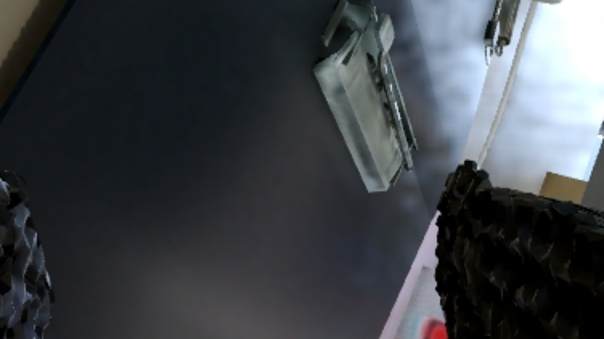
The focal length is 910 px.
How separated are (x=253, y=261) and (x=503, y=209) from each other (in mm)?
222

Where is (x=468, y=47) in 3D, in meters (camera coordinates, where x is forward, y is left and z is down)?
(0.452, -0.081, -0.060)

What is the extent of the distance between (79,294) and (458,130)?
11.47 inches

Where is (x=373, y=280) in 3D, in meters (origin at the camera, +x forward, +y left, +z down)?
(0.421, -0.033, 0.051)

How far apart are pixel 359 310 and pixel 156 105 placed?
21.8 centimetres

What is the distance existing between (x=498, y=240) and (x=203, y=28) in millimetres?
162

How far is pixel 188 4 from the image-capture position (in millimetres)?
223

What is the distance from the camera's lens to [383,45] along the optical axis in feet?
0.97

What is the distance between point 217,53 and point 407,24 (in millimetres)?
133

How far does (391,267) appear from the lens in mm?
440

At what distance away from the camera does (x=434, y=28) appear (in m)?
0.39

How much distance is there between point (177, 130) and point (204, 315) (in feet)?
0.23

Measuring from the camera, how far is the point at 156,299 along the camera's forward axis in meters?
0.25

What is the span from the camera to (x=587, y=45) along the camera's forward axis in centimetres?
92.5

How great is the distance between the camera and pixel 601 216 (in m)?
0.07

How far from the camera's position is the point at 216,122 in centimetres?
25.1

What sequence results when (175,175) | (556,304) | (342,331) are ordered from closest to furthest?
1. (556,304)
2. (175,175)
3. (342,331)

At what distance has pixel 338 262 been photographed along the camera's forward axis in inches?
14.62

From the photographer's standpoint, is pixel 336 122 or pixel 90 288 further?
pixel 336 122

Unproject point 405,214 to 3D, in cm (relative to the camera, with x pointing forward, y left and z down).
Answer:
(43.5, -4.9, 2.1)

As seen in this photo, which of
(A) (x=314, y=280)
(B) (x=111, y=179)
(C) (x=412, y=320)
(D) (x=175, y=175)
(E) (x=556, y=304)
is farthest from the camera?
(C) (x=412, y=320)

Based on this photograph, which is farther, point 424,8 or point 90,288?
point 424,8

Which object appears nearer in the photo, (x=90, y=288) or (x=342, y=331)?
(x=90, y=288)
